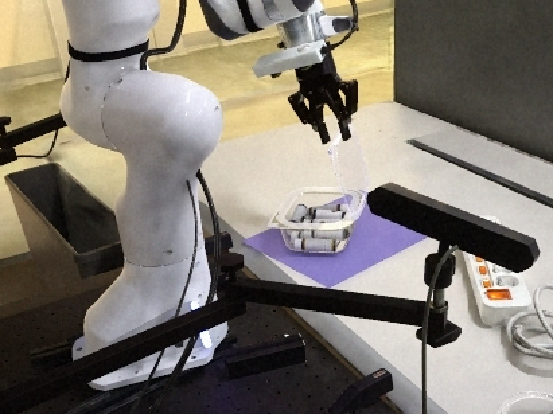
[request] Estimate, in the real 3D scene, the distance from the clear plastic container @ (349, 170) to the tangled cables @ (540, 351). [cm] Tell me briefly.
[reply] The Euclidean distance from the clear plastic container @ (349, 170) to the tangled cables @ (540, 351) measures 49 cm.
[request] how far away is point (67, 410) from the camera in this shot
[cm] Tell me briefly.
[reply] The depth of point (67, 410) is 96 cm.
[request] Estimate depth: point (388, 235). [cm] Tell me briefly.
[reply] In camera coordinates, point (388, 235) has a depth of 144 cm.
